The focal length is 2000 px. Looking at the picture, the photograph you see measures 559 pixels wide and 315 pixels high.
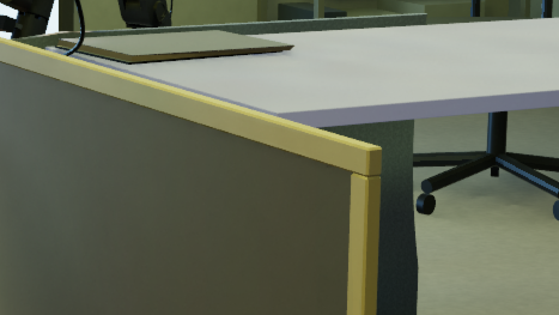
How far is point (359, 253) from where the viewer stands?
168.4cm

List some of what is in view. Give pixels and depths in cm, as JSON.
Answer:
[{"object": "flat rectangular panel", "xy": [174, 41], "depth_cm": 324.1}]

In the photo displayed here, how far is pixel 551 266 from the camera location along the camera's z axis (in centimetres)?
480.3

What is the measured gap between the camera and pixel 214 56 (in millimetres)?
3159

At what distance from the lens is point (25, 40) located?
324.5 cm

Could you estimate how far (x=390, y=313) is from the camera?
12.305 feet

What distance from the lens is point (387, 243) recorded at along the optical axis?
3.732 m

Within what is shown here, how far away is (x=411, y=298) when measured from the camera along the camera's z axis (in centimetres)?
377.1
